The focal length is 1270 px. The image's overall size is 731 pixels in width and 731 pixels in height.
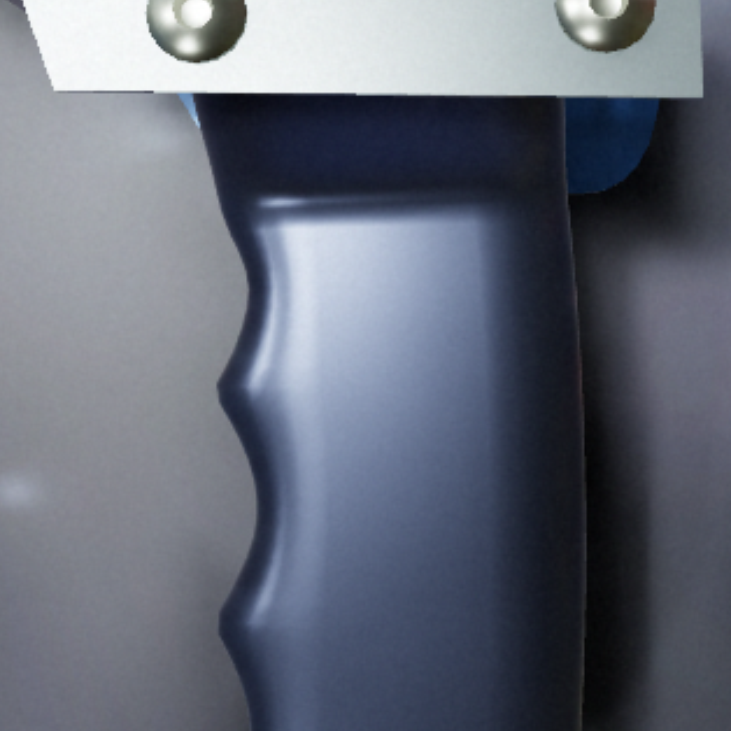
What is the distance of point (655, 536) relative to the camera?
17.3cm

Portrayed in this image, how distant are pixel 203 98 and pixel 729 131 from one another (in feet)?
0.282

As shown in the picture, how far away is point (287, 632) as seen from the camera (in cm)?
12.5

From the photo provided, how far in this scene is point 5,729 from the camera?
7.08 inches

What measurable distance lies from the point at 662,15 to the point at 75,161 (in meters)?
0.097

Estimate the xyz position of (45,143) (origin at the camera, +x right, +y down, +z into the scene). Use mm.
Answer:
(-44, -31, 175)

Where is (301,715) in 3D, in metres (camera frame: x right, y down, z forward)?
(-0.006, 0.033, 0.125)

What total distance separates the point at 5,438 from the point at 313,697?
72 mm

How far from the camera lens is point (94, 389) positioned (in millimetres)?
177

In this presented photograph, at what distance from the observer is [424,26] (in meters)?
0.103

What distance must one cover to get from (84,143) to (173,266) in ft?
0.069

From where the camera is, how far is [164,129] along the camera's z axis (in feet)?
0.571

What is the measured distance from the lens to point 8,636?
0.587 ft

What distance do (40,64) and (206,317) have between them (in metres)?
0.042

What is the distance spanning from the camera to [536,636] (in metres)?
0.124

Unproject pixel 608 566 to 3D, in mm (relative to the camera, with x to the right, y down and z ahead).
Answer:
(33, 27, 174)

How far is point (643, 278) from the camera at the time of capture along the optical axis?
0.562 feet
